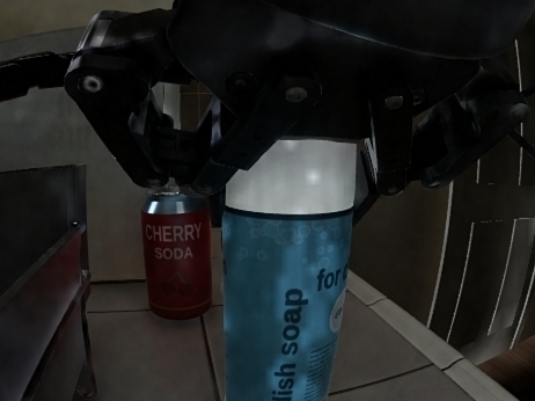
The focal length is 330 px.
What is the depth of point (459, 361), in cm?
20.6
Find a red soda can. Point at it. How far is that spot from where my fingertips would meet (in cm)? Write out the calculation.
Where the fingertips would meet: pixel (280, 211), depth ≈ 17.0 cm
Red soda can: pixel (168, 213), depth ≈ 28.0 cm
Forward = object depth - fingertip depth = 28.0 - 17.0 = 11.0 cm
Right of the fingertips ≈ -7.4 cm
Down from the fingertips ≈ -0.3 cm
Straight-line distance = sqrt(forward^2 + right^2 + down^2) = sqrt(11.0^2 + (-7.4)^2 + (-0.3)^2) = 13.3 cm
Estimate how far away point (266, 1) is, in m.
0.041
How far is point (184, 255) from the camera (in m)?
0.290
